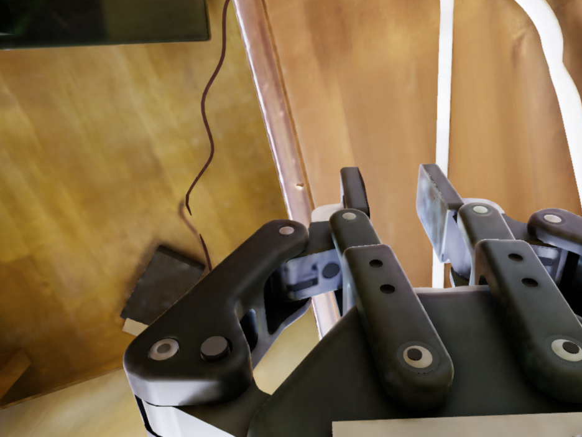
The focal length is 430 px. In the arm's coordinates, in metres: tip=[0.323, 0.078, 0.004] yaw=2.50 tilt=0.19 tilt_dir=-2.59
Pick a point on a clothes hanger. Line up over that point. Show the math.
Clothes hanger: at (565, 90)
Where the gripper would land: (352, 151)
Error right in the picture ≈ 0.116 m
Error up in the picture ≈ 0.030 m
Picture right, in the arm's axes = (cos(yaw), sin(yaw)) = (cos(2.50), sin(2.50)) = (-0.801, 0.598)
Picture up, in the arm's axes = (-sin(yaw), cos(yaw)) = (-0.598, -0.801)
Move = error right · picture right + error up · picture up = 0.116 · (-0.801, 0.598) + 0.030 · (-0.598, -0.801) = (-0.111, 0.045) m
Target = tip + move = (0.323, 0.078) + (-0.111, 0.045) = (0.212, 0.123) m
Distance to move = √((-0.111)² + 0.045²) = 0.120 m
Lined up to begin with (within 0.02 m)? 0.120 ≥ 0.02, so no
